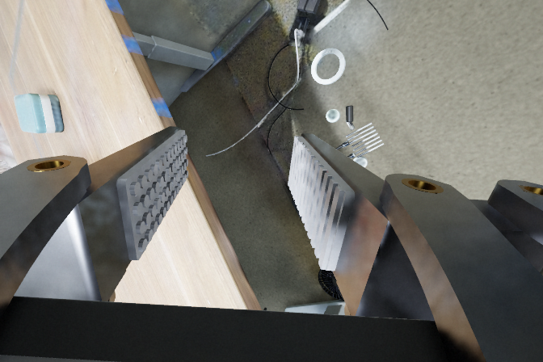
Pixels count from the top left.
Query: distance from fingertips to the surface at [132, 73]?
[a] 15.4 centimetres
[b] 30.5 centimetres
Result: b
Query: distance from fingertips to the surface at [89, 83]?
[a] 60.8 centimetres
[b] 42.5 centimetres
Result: b
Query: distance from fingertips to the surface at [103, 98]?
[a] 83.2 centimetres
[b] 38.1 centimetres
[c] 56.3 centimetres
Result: b
